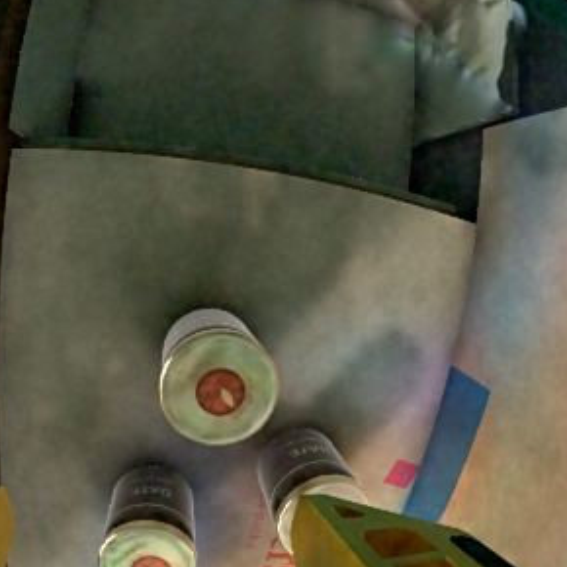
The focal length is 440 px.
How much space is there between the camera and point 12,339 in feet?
0.670

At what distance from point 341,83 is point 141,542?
0.337 metres

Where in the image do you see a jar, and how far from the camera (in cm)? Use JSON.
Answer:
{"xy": [229, 397], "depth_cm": 17.2}

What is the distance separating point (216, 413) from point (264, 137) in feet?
0.714

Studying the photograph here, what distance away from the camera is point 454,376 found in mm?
262

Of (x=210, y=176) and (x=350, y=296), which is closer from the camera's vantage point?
(x=210, y=176)

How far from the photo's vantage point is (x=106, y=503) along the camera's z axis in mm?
225

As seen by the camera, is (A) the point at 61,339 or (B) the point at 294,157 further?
(B) the point at 294,157

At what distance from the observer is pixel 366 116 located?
0.335 metres

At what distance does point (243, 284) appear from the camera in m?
0.232

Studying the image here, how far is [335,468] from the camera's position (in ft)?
0.660

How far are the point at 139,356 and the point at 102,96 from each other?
197mm

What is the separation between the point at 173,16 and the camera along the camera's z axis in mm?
294

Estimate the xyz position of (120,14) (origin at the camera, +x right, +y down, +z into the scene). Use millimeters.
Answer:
(-107, -212, 284)

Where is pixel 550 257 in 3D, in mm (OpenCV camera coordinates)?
(136, -19, 200)

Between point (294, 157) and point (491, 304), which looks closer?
point (491, 304)

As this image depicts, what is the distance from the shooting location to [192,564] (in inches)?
6.93

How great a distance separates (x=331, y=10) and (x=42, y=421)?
14.51 inches
